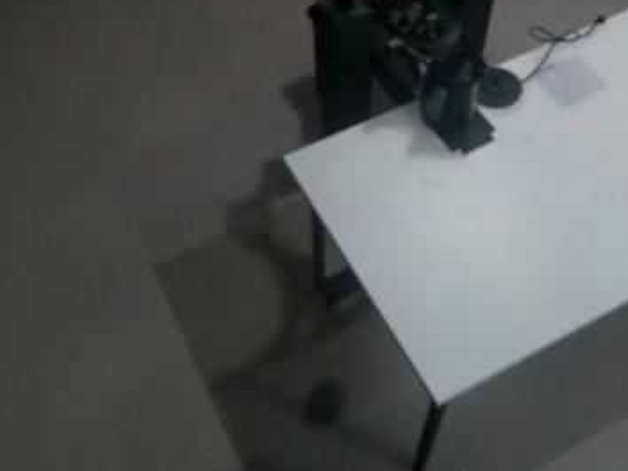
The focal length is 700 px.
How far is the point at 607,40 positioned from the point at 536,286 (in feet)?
2.951

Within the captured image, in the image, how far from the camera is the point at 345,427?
2272 millimetres

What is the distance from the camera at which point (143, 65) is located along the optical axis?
3.173 meters

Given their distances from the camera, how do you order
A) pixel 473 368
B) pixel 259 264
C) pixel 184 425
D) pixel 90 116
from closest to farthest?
pixel 473 368
pixel 184 425
pixel 259 264
pixel 90 116

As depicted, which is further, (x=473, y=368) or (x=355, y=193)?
(x=355, y=193)

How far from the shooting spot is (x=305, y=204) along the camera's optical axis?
2729mm

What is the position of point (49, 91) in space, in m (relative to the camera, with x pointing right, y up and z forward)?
(-1.189, 0.645, 3.108)

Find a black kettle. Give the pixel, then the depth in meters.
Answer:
(462,72), 1.899 meters

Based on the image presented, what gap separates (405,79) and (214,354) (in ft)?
3.701

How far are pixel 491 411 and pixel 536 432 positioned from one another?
0.478 feet

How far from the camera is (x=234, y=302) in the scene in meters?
2.519

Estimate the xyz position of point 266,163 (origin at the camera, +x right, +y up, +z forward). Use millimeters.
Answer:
(-193, 296, 2843)

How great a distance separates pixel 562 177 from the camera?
1.825m

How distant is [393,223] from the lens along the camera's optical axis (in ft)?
5.814

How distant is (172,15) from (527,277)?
2364 millimetres

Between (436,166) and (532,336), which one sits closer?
(532,336)

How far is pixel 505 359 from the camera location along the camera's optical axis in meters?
1.574

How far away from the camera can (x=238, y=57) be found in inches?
124.87
